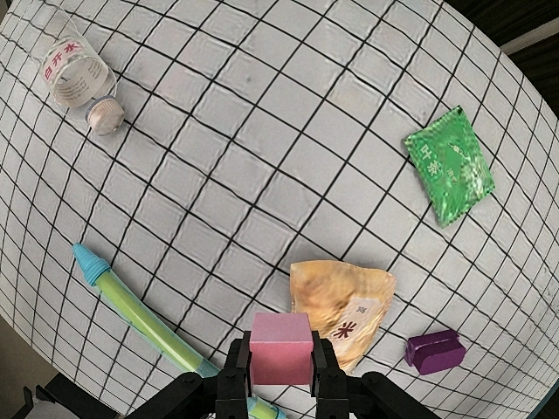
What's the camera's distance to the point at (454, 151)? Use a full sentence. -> The estimated depth of the point at (454, 151) from the camera is 22.1 centimetres.
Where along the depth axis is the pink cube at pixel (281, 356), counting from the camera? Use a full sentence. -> The camera sees the pink cube at pixel (281, 356) at a depth of 12.6 centimetres.
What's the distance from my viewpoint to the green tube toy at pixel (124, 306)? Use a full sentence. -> The depth of the green tube toy at pixel (124, 306) is 21.9 centimetres.
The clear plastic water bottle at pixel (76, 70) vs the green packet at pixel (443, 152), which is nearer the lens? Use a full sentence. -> Between the clear plastic water bottle at pixel (76, 70) and the green packet at pixel (443, 152), the one more in the foreground is the clear plastic water bottle.
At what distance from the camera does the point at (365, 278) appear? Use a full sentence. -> Measured from the camera, the point at (365, 278) is 20.9 centimetres away.
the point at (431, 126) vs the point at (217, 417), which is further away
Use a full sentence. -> Ranking the point at (431, 126) and the point at (217, 417) by depth, the farther comes out as the point at (431, 126).
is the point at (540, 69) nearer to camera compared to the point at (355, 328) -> Nope
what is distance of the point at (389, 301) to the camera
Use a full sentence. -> Looking through the camera, the point at (389, 301) is about 22.7 centimetres away.
